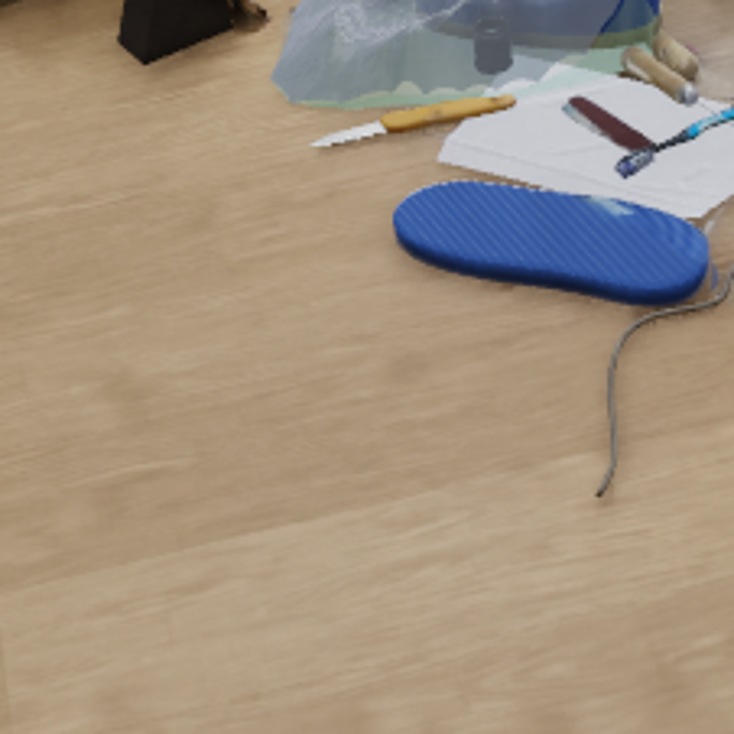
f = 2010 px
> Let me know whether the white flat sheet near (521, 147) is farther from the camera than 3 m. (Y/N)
N.
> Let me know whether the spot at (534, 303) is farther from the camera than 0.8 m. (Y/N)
Y.
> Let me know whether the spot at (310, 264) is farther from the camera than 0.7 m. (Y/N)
Y.
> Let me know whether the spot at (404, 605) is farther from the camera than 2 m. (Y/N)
N.
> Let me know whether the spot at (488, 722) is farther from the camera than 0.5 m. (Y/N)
Y.
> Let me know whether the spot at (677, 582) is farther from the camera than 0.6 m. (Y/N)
Y.
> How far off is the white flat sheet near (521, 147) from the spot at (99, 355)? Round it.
0.4 m.
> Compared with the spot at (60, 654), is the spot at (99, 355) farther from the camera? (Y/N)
Y.
